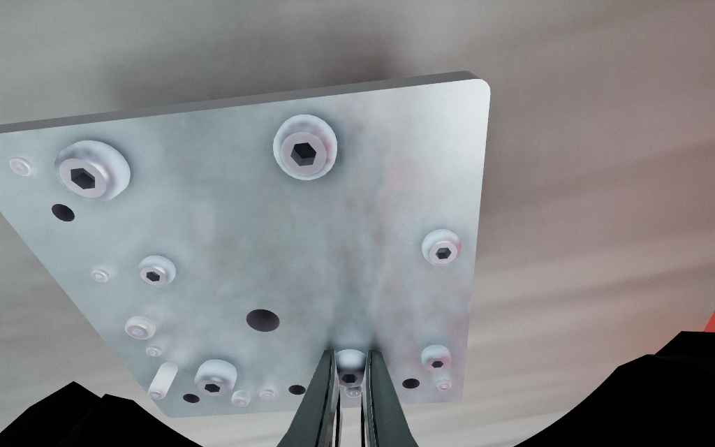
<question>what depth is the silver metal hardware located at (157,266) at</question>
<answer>8.6cm</answer>
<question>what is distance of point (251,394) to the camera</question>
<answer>12.4cm</answer>
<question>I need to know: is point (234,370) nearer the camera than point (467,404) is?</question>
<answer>yes</answer>
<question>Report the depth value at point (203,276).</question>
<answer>9.3cm</answer>
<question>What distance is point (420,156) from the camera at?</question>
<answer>7.4cm</answer>
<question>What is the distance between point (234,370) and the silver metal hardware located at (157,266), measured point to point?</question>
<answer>4.7cm</answer>
